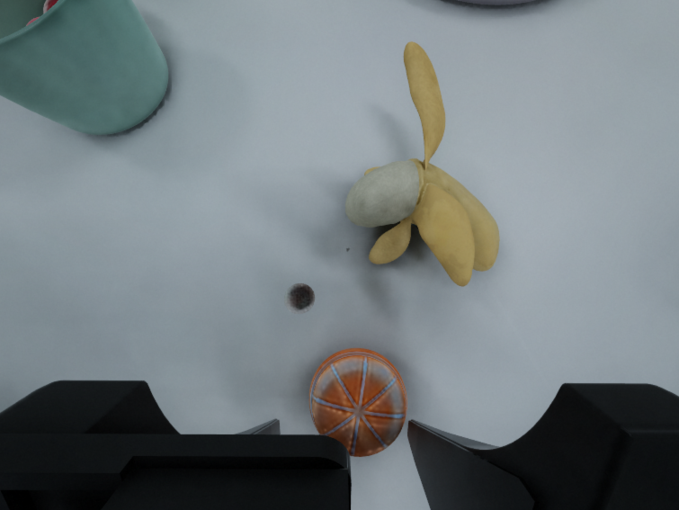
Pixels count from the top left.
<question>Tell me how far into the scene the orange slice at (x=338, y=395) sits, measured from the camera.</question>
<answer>12.8 cm</answer>
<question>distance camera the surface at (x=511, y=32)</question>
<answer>21.5 cm</answer>
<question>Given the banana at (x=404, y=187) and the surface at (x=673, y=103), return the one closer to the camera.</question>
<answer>the banana at (x=404, y=187)</answer>
